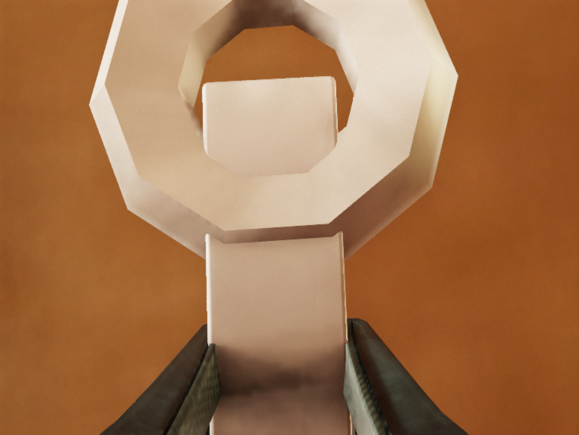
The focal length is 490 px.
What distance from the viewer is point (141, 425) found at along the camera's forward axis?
0.062 meters

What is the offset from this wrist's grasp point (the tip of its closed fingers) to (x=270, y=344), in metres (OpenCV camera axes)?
(-0.002, -0.004, -0.012)

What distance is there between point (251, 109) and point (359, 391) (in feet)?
0.171

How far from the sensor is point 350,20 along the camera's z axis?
9.1cm

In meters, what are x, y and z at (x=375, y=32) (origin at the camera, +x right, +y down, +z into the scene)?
(0.016, -0.034, 0.089)

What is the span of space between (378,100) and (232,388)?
0.188 ft

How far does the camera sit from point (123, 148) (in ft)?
0.293

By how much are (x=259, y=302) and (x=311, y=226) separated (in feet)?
0.054

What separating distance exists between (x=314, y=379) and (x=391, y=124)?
0.047m

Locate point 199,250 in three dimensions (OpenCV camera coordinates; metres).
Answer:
(-0.017, 0.006, 0.094)

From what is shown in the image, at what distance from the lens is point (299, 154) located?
0.089m

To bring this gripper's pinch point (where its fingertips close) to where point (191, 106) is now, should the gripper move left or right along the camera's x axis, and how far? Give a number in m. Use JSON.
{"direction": "left", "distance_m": 0.018}

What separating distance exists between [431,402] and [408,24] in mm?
63

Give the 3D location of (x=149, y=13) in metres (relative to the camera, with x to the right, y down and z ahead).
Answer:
(-0.026, -0.038, 0.090)

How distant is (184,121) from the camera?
9.1 cm

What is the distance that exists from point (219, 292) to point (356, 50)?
51 mm

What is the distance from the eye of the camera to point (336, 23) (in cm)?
9.3

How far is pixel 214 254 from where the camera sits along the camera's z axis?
0.088 meters

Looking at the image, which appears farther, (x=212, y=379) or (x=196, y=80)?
(x=196, y=80)

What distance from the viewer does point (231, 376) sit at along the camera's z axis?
0.282 ft

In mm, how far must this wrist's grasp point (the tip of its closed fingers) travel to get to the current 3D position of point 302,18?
67

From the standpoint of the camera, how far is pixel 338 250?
0.286ft
